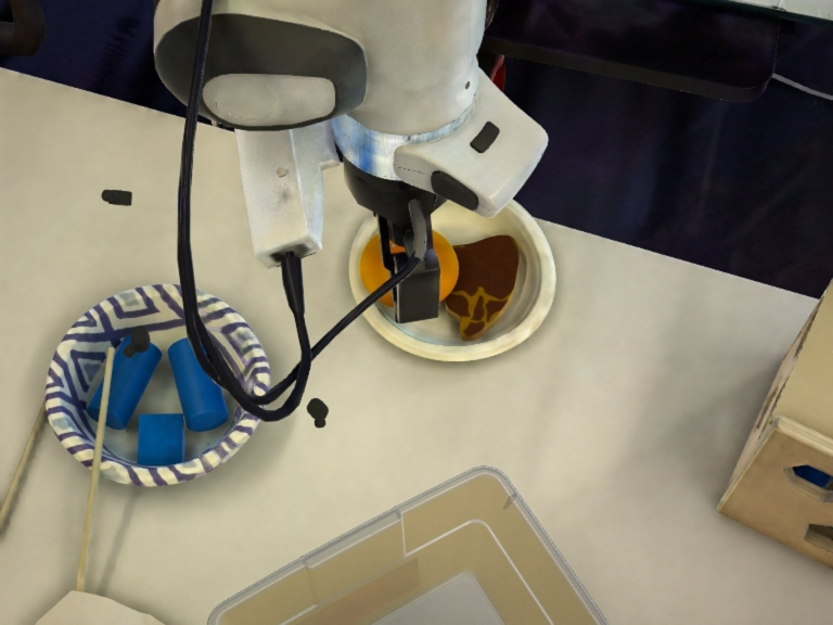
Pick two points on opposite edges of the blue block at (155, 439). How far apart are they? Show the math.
Physical span ≈ 3.2 cm
Opposite edges: (138, 439), (185, 439)
Span in pixels = 185 - 138 = 47 px
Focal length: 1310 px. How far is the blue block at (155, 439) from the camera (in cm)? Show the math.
Depth = focal length * physical span / span in pixels = 1310 * 3.2 / 47 = 89.2 cm
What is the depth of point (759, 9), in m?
0.924
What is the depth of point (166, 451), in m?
0.884
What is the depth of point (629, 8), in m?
0.927
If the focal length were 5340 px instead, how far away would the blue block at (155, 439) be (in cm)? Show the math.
Depth = focal length * physical span / span in pixels = 5340 * 3.2 / 47 = 363.6 cm
